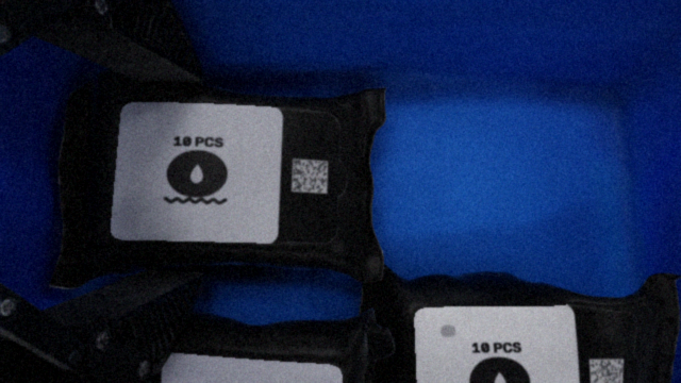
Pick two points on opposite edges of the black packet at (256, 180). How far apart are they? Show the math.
Real size ≈ 12.7 cm
Opposite edges: (58, 178), (373, 182)
Apparent size = √((373 − 58)² + (182 − 178)²) = 315 px
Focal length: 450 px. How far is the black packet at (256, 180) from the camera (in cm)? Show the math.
Distance = focal length × real size ÷ apparent size = 450 × 12.7 ÷ 315 = 18.1 cm
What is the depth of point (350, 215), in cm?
18.5
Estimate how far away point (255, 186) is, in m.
0.175
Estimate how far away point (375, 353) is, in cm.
17.4
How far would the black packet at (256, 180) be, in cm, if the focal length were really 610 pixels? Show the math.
Distance = focal length × real size ÷ apparent size = 610 × 12.7 ÷ 315 = 24.6 cm
